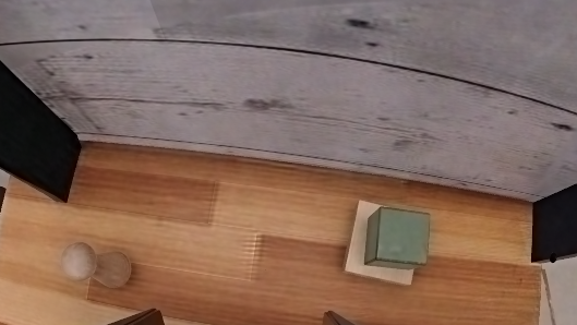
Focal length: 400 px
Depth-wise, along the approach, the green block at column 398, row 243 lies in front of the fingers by 0.071 meters.
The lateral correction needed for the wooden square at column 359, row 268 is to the right.
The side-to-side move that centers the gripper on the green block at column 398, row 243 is 0.075 meters right.
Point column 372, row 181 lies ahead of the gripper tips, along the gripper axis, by 0.134 meters.
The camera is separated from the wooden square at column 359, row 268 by 0.228 meters.
